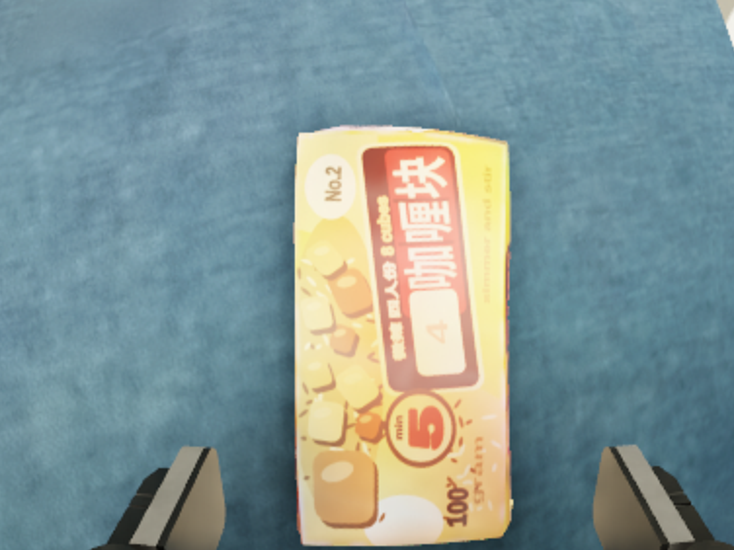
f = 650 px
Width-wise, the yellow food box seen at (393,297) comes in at 7.7 centimetres.
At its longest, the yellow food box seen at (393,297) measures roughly 15.4 centimetres.
